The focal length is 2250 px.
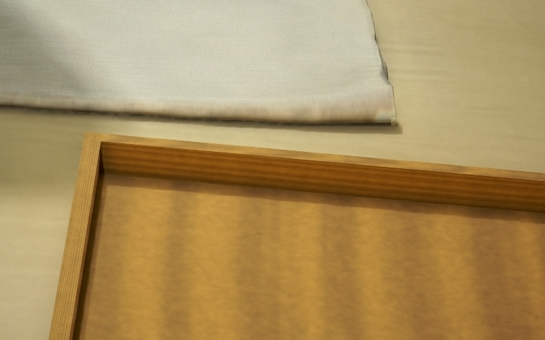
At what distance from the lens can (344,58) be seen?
116.9 cm

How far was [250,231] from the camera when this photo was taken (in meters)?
1.011

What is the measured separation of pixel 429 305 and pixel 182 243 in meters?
0.113

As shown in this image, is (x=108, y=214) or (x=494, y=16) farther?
(x=494, y=16)

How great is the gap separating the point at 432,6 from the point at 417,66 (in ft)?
0.271

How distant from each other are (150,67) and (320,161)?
0.475 ft

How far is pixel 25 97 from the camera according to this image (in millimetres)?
1108

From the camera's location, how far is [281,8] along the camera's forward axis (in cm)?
123.1

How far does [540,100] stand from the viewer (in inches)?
46.36

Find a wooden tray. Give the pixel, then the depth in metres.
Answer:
(230,166), 1.042 metres

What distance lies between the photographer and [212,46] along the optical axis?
1.175m

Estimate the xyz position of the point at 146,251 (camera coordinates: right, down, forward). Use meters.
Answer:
(-0.055, 0.036, 0.986)

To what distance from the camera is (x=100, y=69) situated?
114.2 centimetres

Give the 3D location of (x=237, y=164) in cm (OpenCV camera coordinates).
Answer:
(-1.6, -0.3, 104.2)

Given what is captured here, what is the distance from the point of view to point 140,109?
1114 mm

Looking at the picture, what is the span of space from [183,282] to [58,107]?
0.177 metres

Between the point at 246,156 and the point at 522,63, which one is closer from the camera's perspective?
the point at 246,156

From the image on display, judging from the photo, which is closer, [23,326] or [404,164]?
[23,326]
